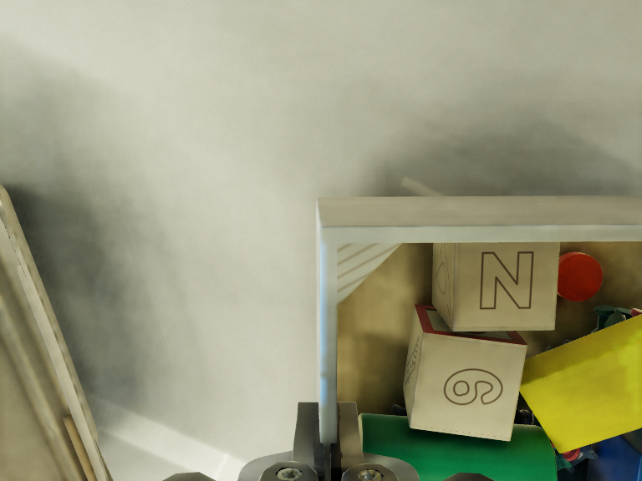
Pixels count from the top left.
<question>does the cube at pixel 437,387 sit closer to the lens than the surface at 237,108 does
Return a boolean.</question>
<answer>True</answer>
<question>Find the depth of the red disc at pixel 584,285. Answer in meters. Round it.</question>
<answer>Approximately 0.19 m.</answer>
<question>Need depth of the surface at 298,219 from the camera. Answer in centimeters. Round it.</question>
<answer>Approximately 22 cm.</answer>
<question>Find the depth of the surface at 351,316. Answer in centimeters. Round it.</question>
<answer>Approximately 20 cm.</answer>
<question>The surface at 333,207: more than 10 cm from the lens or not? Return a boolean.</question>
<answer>True</answer>
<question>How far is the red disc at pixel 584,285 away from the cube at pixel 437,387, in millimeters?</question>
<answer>Approximately 63 mm.</answer>
